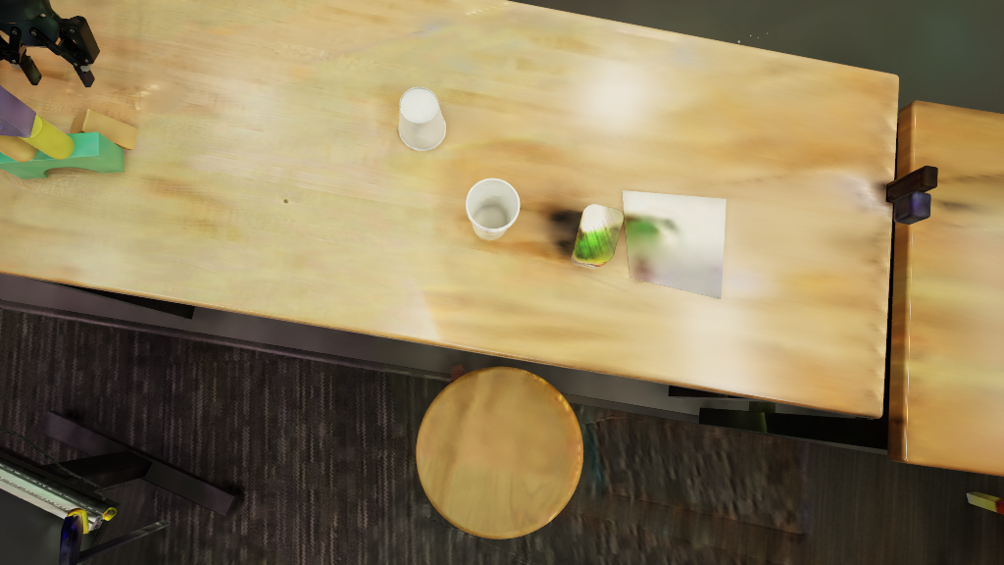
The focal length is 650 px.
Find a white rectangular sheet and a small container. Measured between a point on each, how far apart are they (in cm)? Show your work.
White rectangular sheet: at (685, 251), depth ≈ 105.2 cm
Small container: at (607, 220), depth ≈ 96.3 cm
Difference in the image plane ≈ 14.7 cm
Depth difference = 105.2 - 96.3 = 8.9 cm
Distance = sqrt(difference in the image plane^2 + depth difference^2) = sqrt(14.7^2 + 8.9^2) = 17.2 cm
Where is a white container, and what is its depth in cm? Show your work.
Pixel: (493, 210)
Opposite edges: (471, 187), (510, 226)
Apparent size = sqrt((510 - 471)^2 + (226 - 187)^2) = 55 px
Real size ≈ 7.9 cm
Distance from the camera = focal length * real size / apparent size = 650 * 7.9 / 55 = 93.4 cm
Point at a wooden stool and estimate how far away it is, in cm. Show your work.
Pixel: (518, 476)
Opposite edges: (482, 537), (516, 367)
Apparent size = sqrt((516 - 482)^2 + (537 - 367)^2) = 173 px
Real size ≈ 32.8 cm
Distance from the camera = focal length * real size / apparent size = 650 * 32.8 / 173 = 123.2 cm
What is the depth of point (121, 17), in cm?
106.0
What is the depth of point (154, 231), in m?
1.007
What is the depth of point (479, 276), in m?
1.027
